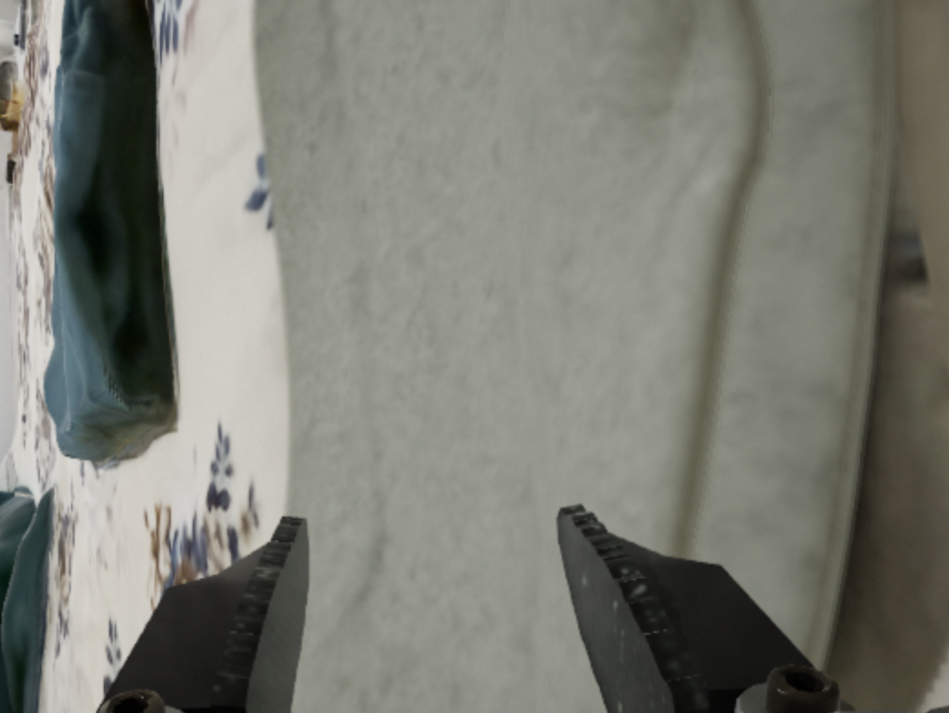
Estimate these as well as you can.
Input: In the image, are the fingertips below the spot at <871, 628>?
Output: nope
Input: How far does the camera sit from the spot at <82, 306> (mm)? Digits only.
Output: 489
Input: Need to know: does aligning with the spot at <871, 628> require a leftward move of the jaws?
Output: nope
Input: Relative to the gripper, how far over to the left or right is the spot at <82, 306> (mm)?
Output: 188 left
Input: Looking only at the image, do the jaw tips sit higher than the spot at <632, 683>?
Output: yep
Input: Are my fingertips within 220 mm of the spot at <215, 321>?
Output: nope
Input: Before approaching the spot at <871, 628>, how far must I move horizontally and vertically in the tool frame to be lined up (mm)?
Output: 86 right and 25 down
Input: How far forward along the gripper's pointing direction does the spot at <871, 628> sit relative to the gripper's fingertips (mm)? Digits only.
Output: 17
